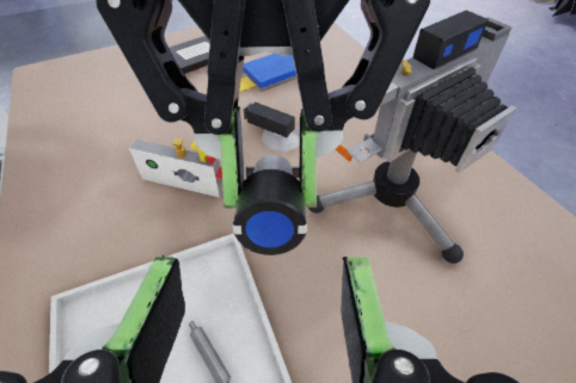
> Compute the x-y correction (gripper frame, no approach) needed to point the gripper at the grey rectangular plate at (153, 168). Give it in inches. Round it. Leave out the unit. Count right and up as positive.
(-6, -3)
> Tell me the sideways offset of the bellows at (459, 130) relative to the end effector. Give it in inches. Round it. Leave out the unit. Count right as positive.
5
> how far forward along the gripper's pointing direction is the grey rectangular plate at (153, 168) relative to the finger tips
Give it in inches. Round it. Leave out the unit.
11
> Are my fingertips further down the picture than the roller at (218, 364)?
no
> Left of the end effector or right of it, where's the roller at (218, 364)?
left
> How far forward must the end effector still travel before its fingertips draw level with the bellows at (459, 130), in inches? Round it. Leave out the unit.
6
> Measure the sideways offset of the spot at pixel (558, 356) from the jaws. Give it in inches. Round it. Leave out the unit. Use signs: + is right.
10
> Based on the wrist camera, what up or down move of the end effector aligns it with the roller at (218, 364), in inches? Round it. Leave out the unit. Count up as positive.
-7
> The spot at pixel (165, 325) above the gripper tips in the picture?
no
